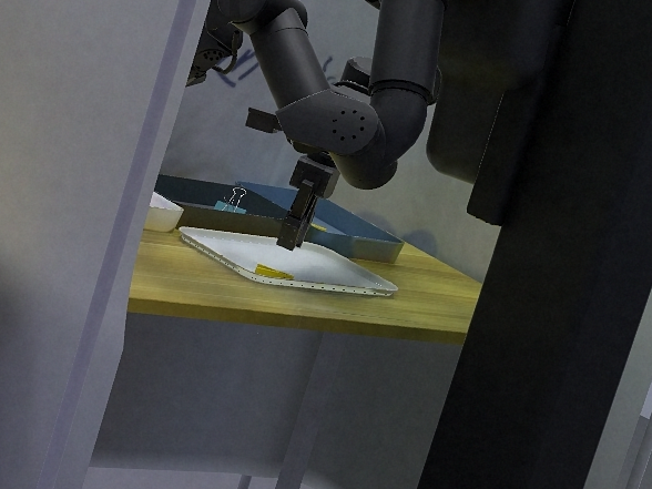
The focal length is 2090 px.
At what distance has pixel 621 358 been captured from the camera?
2861 millimetres

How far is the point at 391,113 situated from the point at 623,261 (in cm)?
38.4

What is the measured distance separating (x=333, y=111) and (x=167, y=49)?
13.63 inches

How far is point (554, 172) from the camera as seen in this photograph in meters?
2.805

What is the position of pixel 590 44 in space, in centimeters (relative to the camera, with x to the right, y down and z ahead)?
(35.2, -26.6, 277.8)

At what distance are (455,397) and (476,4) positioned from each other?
1.780 ft

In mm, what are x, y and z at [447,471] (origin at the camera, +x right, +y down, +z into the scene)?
(168, 315, 2901)

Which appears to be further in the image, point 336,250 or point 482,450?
point 336,250

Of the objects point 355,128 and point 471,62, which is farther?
point 471,62

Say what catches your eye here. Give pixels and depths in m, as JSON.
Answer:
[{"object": "white tray", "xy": [307, 266], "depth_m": 3.217}]

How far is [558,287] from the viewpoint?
9.147 ft

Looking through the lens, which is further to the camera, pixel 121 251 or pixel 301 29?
pixel 301 29

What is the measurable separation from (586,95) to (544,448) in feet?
1.563

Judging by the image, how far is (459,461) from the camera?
288.7 centimetres

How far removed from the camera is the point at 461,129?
291.0cm

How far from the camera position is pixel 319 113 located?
8.700 ft

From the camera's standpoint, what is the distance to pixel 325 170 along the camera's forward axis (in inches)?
118.40

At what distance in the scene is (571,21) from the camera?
280.4 centimetres
